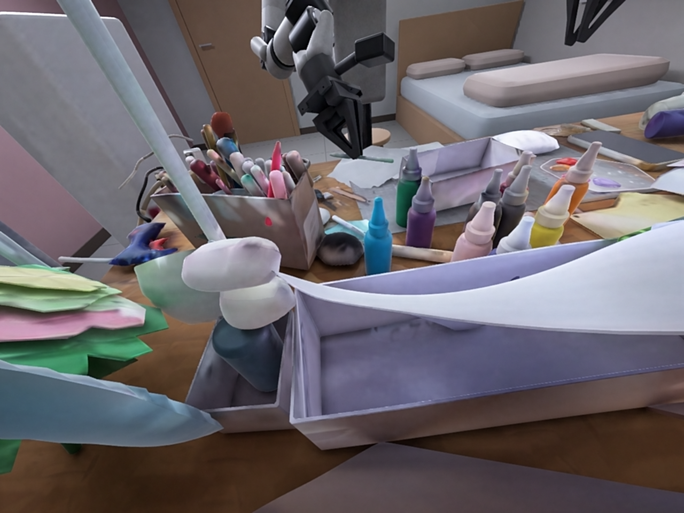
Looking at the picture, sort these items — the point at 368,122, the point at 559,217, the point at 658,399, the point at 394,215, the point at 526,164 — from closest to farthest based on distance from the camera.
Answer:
the point at 658,399, the point at 559,217, the point at 526,164, the point at 394,215, the point at 368,122

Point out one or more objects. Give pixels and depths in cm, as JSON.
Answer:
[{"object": "white paper sheet", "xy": [650, 300], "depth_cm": 4.9}, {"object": "blue glue gun", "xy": [137, 250], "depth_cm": 35.8}, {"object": "rack", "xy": [93, 38], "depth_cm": 12.0}, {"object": "light blue sheet", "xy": [157, 418], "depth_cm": 10.3}]

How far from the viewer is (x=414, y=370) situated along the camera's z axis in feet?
0.673

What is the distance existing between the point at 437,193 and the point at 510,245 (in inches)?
6.66

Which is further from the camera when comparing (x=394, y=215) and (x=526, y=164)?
(x=394, y=215)

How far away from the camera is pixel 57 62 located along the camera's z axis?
0.542 metres

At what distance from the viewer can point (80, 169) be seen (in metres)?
0.686

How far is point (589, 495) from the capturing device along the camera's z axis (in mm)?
85

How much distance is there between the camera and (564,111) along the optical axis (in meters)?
1.408

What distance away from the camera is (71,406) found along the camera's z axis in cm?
7.5

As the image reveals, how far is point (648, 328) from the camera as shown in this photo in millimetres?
35

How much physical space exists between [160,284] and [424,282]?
0.713 ft

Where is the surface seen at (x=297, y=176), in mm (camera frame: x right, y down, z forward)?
(-54, -97, 284)

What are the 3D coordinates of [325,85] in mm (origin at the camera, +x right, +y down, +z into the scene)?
(-23, -230, 316)

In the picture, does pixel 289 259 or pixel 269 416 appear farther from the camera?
pixel 289 259

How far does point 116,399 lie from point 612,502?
0.571ft

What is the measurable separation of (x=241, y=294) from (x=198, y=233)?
0.734 feet

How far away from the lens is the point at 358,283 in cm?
17.9
